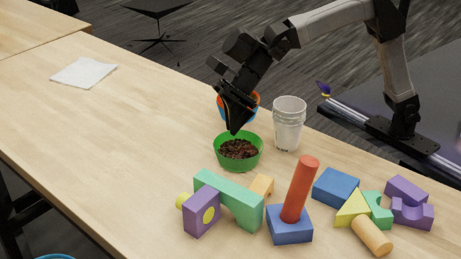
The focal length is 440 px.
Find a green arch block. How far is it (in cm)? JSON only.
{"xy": [377, 212], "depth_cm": 86.9}
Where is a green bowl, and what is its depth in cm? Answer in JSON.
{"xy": [219, 140], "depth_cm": 108.9}
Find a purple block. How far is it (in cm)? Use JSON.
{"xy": [190, 223], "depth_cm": 86.7}
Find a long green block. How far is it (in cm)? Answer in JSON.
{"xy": [233, 196], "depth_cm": 87.1}
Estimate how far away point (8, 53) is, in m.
1.648
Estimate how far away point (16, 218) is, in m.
1.863
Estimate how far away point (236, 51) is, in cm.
100.5
